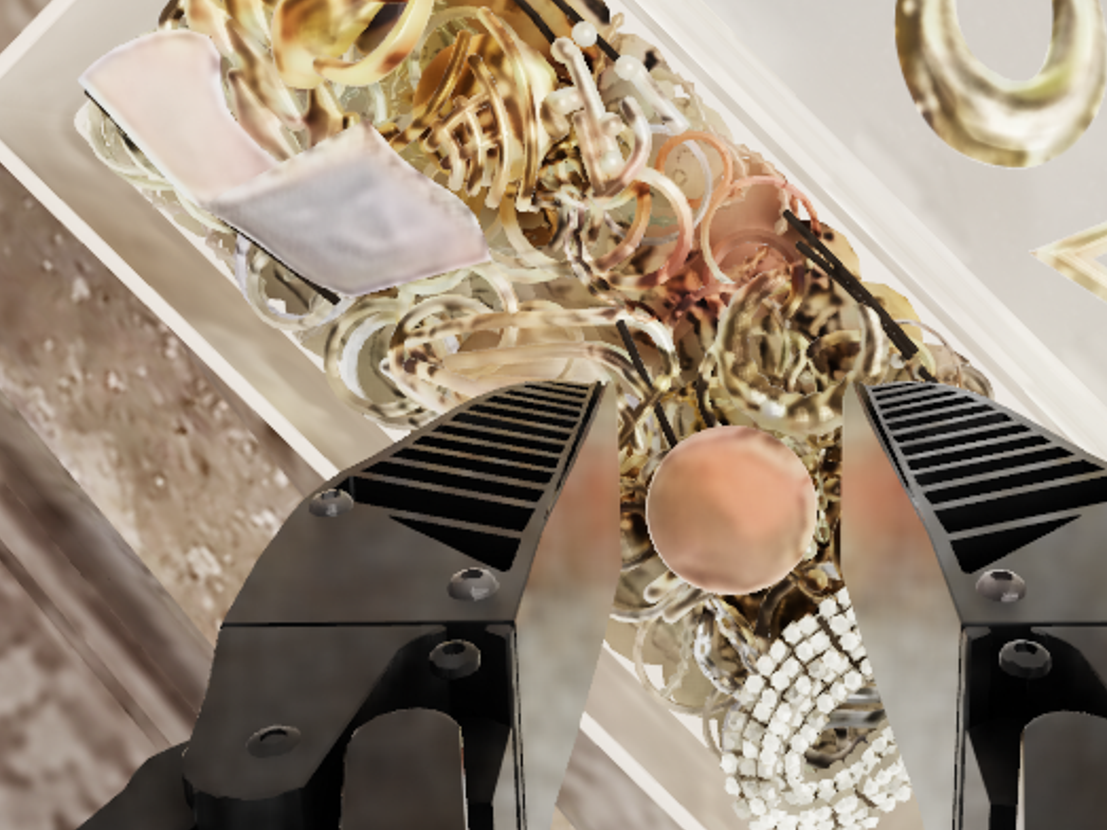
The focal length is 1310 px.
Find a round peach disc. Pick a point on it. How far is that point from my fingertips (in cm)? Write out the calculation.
Where the fingertips would meet: pixel (730, 465), depth ~ 16.0 cm
Round peach disc: pixel (758, 492), depth ~ 17.3 cm
Forward = object depth - fingertip depth = 17.3 - 16.0 = 1.3 cm
Right of the fingertips ~ 0.4 cm
Down from the fingertips ~ 0.5 cm
Total distance = sqrt(forward**2 + right**2 + down**2) = sqrt(1.3**2 + 0.4**2 + 0.5**2) = 1.4 cm
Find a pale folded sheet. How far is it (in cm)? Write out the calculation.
Pixel: (379, 238)
Edge pixels: (113, 48), (446, 272)
Apparent size = sqrt((446 - 113)**2 + (272 - 48)**2) = 401 px
True size ~ 5.3 cm
Distance = focal length * true size / apparent size = 1310 * 5.3 / 401 = 17.3 cm
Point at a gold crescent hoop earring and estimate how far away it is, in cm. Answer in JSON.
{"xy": [1061, 100], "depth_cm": 16.6}
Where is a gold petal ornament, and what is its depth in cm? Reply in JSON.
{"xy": [259, 98], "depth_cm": 17.2}
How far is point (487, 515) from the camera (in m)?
0.119
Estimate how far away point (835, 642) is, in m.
0.172
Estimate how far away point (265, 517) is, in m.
0.671
